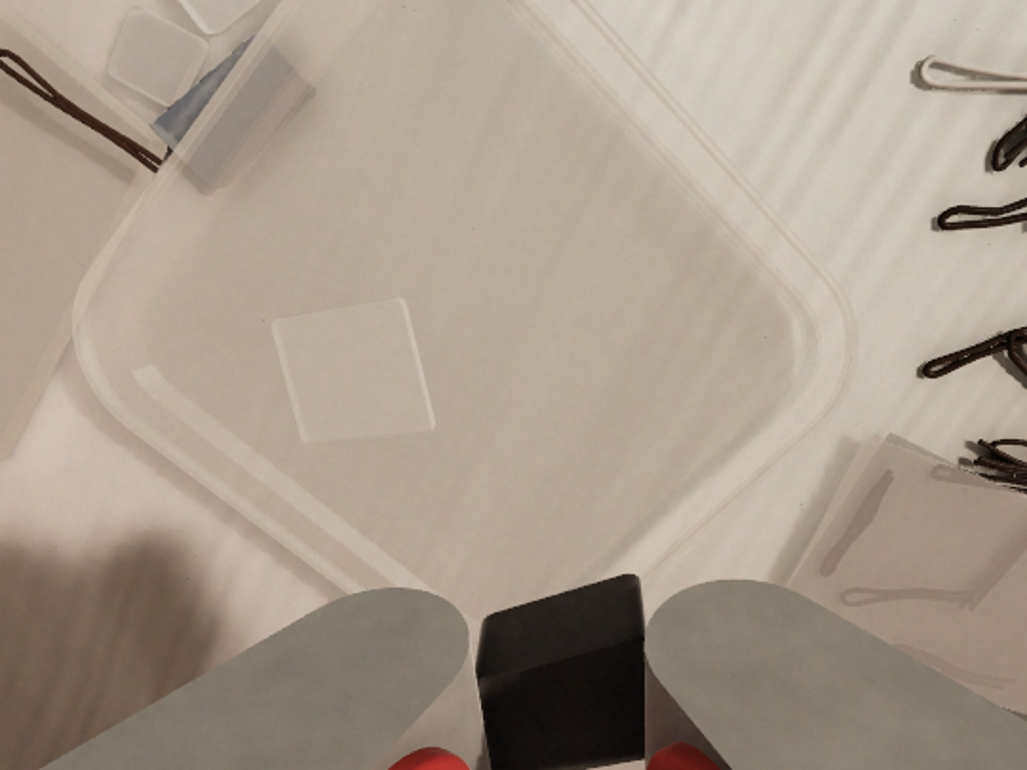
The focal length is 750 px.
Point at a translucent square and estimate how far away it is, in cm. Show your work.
Pixel: (368, 388)
Edges: (336, 306), (368, 439)
Size in pixels = √((368 - 336)² + (439 - 306)²) = 137 px
Physical size ≈ 3.3 cm
Distance from the camera = focal length × physical size / size in pixels = 750 × 3.3 / 137 = 18.1 cm
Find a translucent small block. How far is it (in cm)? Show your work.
Pixel: (153, 65)
Edges: (136, 91), (172, 23)
Size in pixels = √((172 - 136)² + (91 - 23)²) = 77 px
Physical size ≈ 1.6 cm
Distance from the camera = focal length × physical size / size in pixels = 750 × 1.6 / 77 = 15.6 cm
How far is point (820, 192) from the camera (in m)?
0.173
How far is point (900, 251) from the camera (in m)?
0.178
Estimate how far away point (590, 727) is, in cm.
8.3
